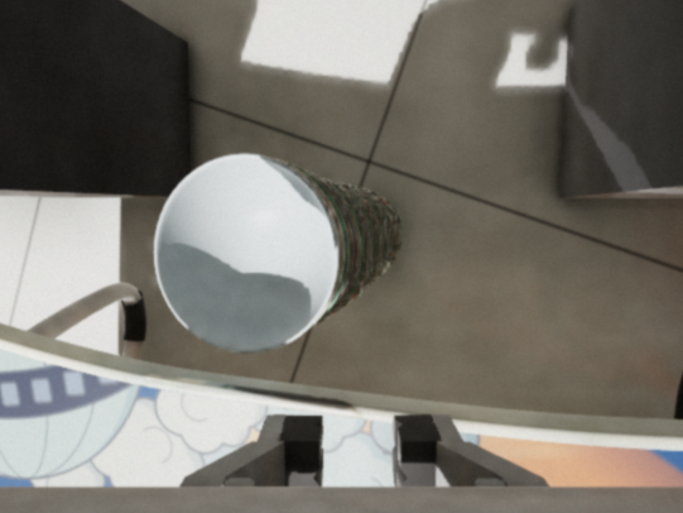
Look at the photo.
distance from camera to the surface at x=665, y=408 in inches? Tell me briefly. Estimated at 14.6 inches.
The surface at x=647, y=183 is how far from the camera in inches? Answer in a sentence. It's roughly 8.1 inches from the lens.
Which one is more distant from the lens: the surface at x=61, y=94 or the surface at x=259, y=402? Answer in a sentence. The surface at x=61, y=94 lies farther out.
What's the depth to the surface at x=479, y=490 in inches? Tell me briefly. Somewhere near 3.0 inches.
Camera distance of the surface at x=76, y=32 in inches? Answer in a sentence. The camera is 12.0 inches from the surface at x=76, y=32.
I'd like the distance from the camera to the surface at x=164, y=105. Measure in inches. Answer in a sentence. That's 15.7 inches.
